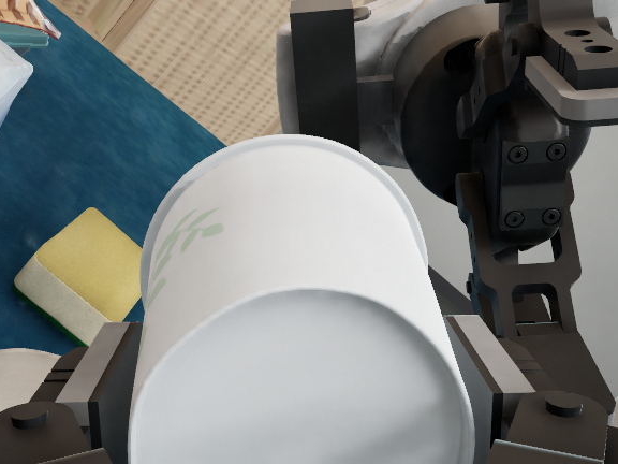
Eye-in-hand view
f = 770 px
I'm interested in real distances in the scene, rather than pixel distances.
[request] How far is pixel (x=392, y=342) from pixel (x=0, y=329)? Spell it out.
[reply] three hundred eighty-nine millimetres
[request] depth from camera for pixel (x=38, y=364)
Spell it out.
[reply] three hundred eighty millimetres
[request] At what distance from the camera does pixel (x=113, y=424) appear? Spell it out.
[reply] one hundred twenty-four millimetres
[request] Depth estimate for pixel (x=0, y=329), please. Spell it out.
[reply] four hundred fifty-one millimetres
[request] Measured from the camera, is pixel (x=570, y=250) farther than pixel (x=343, y=365)?
[reply] yes
